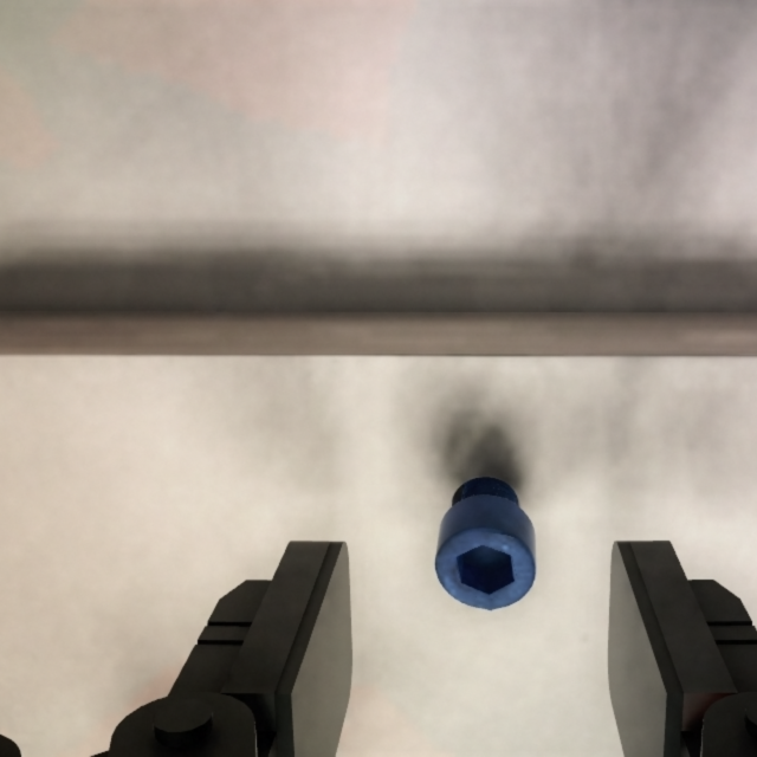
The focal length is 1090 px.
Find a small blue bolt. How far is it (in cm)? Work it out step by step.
Location: (481, 526)
Opposite edges: (437, 543), (535, 543)
Size in the image = 535 − 437 = 98 px
Real size ≈ 1.2 cm
Distance from the camera = focal length × real size ÷ size in the image = 1090 × 1.2 ÷ 98 = 13.3 cm
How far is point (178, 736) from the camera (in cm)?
9.0
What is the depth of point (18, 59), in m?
0.136
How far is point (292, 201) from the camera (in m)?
0.144
